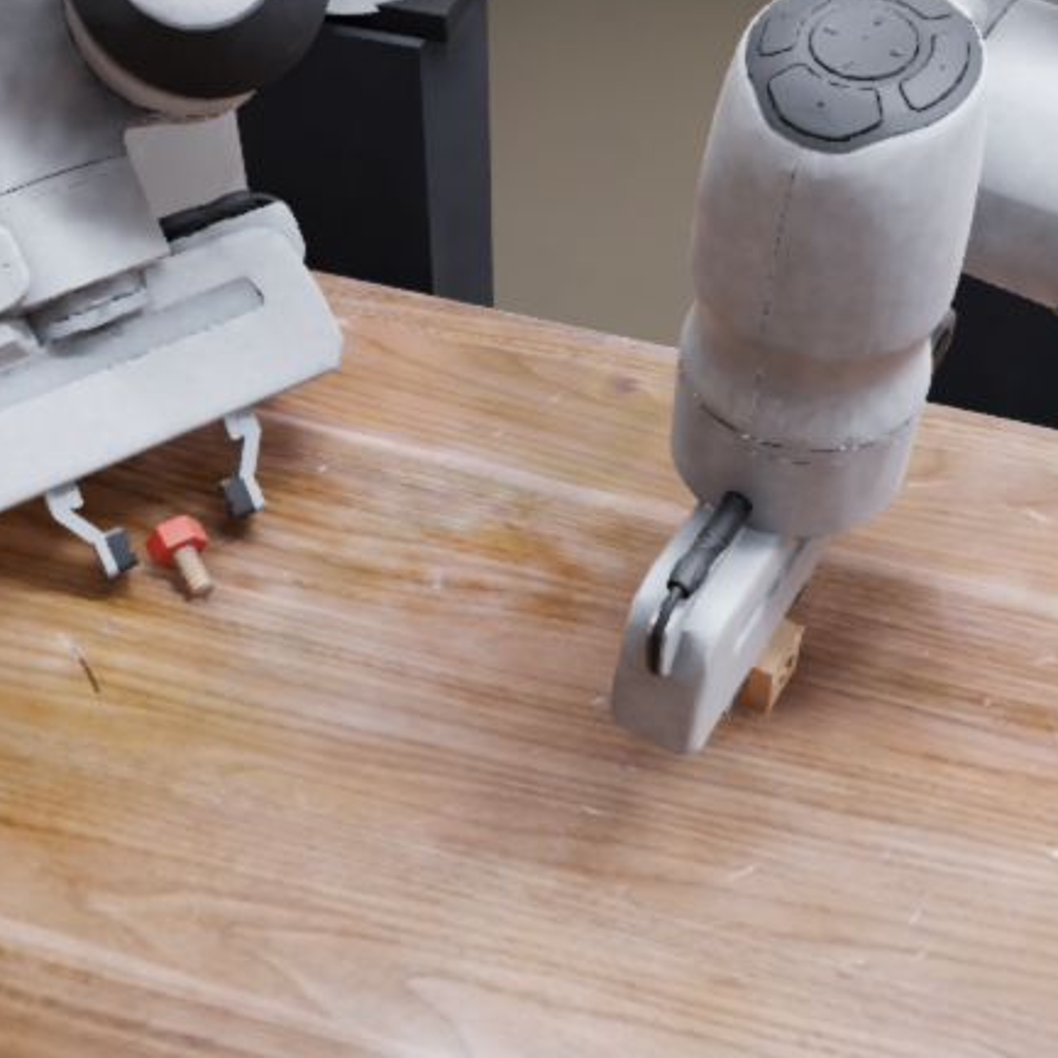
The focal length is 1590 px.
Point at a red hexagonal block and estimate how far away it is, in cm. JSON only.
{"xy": [177, 550], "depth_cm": 71.6}
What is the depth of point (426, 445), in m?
0.782
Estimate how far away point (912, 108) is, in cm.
45.6
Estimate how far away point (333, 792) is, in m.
0.650
